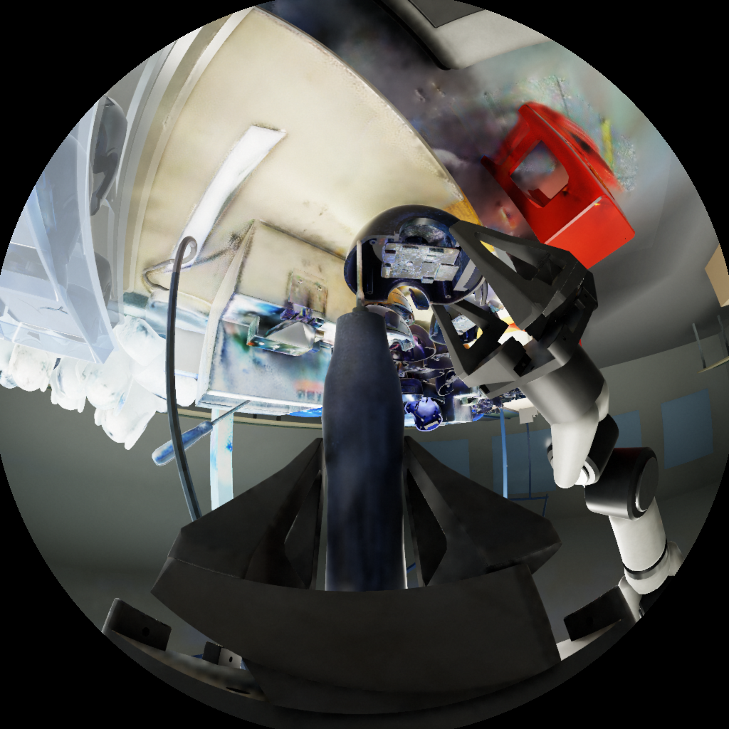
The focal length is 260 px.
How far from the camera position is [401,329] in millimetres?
267

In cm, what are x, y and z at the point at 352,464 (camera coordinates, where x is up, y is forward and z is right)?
(-3.6, 8.8, -0.4)

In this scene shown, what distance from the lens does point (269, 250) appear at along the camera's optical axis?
0.627 ft

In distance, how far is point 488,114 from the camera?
49.8cm

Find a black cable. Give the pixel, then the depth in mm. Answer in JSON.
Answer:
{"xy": [184, 468], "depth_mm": 84}

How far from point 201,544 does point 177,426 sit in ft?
0.254

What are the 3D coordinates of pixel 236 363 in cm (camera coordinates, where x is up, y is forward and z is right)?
(0.1, 20.5, -11.1)

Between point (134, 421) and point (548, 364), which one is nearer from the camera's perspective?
point (548, 364)

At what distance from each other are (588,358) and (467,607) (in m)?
0.174

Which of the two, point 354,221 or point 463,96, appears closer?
point 354,221

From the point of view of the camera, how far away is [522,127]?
1.663 feet

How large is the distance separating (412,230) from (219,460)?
0.369m

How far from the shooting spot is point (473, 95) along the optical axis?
1.442 feet

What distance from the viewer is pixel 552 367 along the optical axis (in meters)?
0.113

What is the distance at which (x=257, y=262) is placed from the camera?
0.596 ft

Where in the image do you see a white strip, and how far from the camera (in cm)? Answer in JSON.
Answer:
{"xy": [242, 168], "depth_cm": 13.5}

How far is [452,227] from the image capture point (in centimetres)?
13.8

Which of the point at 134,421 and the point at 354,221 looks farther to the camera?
the point at 134,421

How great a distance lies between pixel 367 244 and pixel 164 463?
0.246 meters
